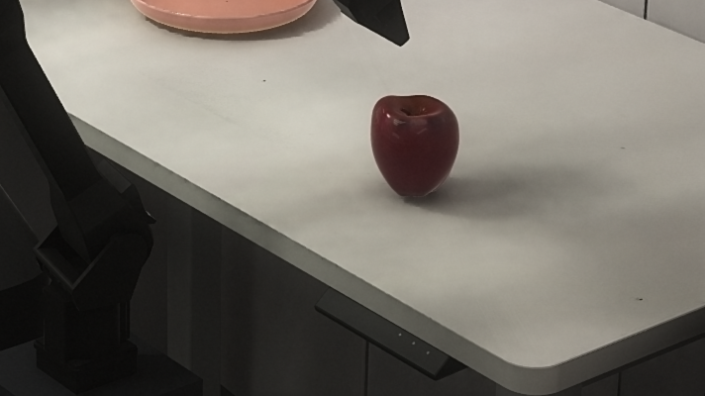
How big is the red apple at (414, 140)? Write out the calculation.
True size: about 8.7 cm
Edges: (414, 95), (414, 197)
Size in pixels = 197 - 95 = 102 px
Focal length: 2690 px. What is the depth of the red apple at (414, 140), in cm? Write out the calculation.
Distance = focal length * true size / size in pixels = 2690 * 8.7 / 102 = 229.4 cm
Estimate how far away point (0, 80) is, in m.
2.09
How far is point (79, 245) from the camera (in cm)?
218.0
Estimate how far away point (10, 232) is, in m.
2.35
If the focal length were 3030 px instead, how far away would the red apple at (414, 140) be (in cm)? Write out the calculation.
Distance = focal length * true size / size in pixels = 3030 * 8.7 / 102 = 258.4 cm
